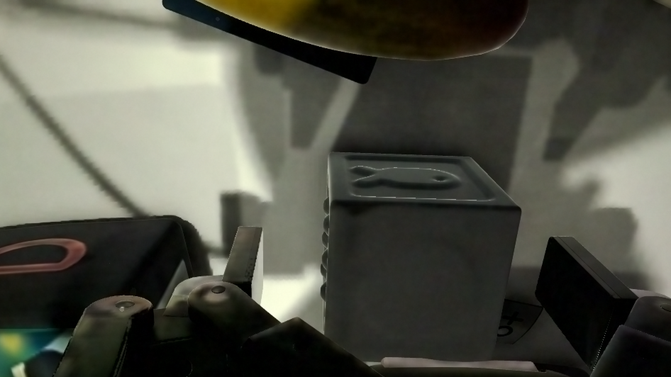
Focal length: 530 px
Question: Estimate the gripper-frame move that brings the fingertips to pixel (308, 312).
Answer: 2.9 cm to the left, 5.0 cm down and 3.5 cm forward

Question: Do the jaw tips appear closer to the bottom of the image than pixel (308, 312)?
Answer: no

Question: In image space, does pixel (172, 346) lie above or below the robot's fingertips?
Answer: below

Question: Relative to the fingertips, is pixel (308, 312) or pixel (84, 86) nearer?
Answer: pixel (308, 312)

